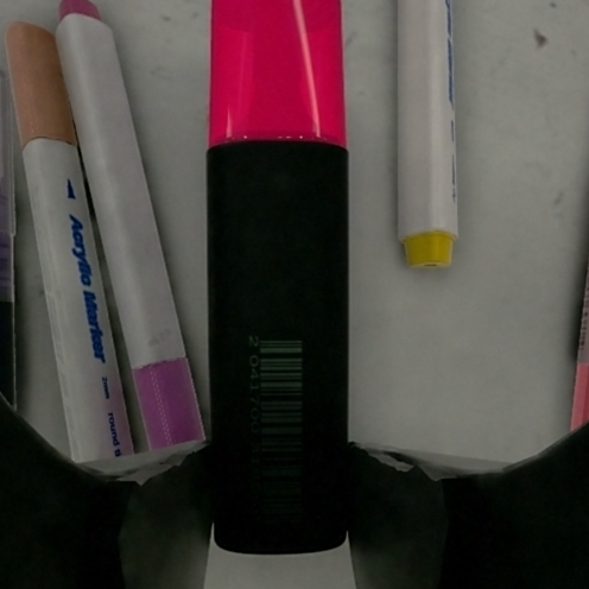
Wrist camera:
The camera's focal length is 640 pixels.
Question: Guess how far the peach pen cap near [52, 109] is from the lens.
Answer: 15.3cm

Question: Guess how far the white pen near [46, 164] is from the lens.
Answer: 14.8cm

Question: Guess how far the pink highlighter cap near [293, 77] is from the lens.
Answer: 11.7cm

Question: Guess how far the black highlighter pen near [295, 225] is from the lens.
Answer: 11.5cm

